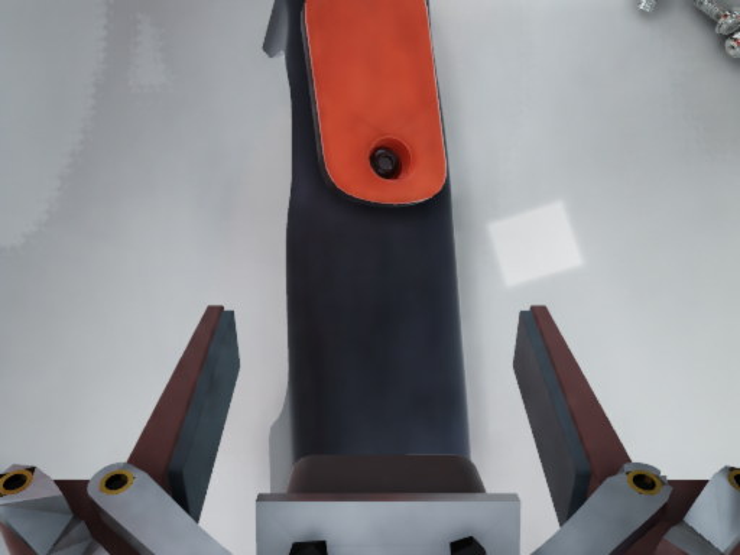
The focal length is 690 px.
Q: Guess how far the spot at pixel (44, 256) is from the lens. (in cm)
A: 33.2
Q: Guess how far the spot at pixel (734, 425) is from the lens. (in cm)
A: 24.3
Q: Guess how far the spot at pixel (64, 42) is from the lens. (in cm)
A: 34.9
